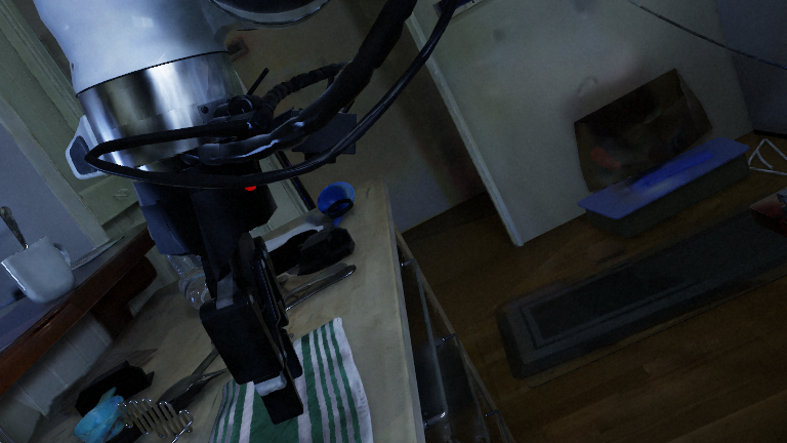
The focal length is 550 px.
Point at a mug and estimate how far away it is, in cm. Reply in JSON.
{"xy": [42, 271], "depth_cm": 93.3}
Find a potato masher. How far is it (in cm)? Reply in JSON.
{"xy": [165, 402], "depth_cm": 61.7}
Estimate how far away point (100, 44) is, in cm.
28.0
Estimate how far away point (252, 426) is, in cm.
57.5
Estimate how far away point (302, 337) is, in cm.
70.5
